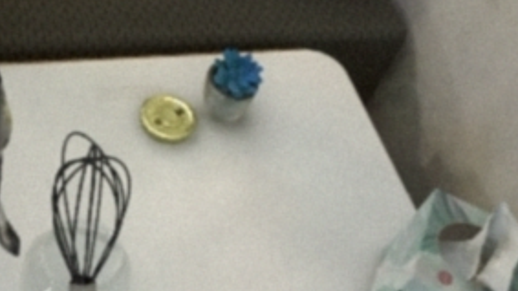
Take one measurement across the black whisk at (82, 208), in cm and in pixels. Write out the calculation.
Actual span ≈ 4.7 cm
Edges: (51, 201), (122, 219)
Span in pixels = √((122 − 51)² + (219 − 201)²) = 73 px
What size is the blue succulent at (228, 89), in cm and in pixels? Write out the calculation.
Actual span ≈ 8.4 cm
Edges: (214, 118), (246, 55)
Span in pixels = √((246 − 214)² + (118 − 55)²) = 71 px
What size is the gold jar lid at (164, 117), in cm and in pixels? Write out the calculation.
Actual span ≈ 6.4 cm
Edges: (141, 110), (195, 128)
Span in pixels = √((195 − 141)² + (128 − 110)²) = 57 px
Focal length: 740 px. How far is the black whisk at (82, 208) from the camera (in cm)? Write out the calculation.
Distance = focal length × actual span ÷ span in pixels = 740 × 4.7 ÷ 73 = 47.6 cm
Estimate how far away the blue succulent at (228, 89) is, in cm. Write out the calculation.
Distance = focal length × actual span ÷ span in pixels = 740 × 8.4 ÷ 71 = 87.5 cm
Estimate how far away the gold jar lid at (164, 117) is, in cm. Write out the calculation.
Distance = focal length × actual span ÷ span in pixels = 740 × 6.4 ÷ 57 = 83.1 cm
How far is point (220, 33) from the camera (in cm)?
103.6
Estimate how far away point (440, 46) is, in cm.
112.5
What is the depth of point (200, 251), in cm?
77.0
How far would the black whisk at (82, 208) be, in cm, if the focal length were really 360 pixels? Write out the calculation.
Distance = focal length × actual span ÷ span in pixels = 360 × 4.7 ÷ 73 = 23.2 cm
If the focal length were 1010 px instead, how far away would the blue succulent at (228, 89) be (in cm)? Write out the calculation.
Distance = focal length × actual span ÷ span in pixels = 1010 × 8.4 ÷ 71 = 119.5 cm
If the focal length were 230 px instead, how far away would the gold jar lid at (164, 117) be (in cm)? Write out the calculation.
Distance = focal length × actual span ÷ span in pixels = 230 × 6.4 ÷ 57 = 25.8 cm
